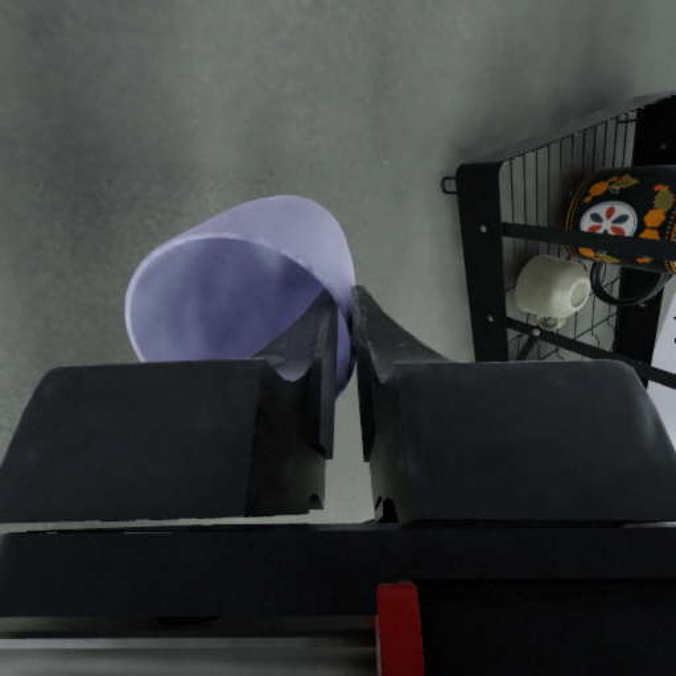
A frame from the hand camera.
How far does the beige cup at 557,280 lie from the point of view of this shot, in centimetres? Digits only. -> 39.3
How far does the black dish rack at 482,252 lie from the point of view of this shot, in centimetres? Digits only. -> 35.8
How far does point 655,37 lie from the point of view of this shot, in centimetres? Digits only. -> 43.2
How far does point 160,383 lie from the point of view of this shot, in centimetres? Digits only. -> 3.3
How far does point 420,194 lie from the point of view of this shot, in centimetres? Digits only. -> 36.7
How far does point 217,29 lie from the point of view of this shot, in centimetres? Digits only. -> 25.5
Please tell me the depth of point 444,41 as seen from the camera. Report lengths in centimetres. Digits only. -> 32.6
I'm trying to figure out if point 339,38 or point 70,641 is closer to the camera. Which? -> point 70,641
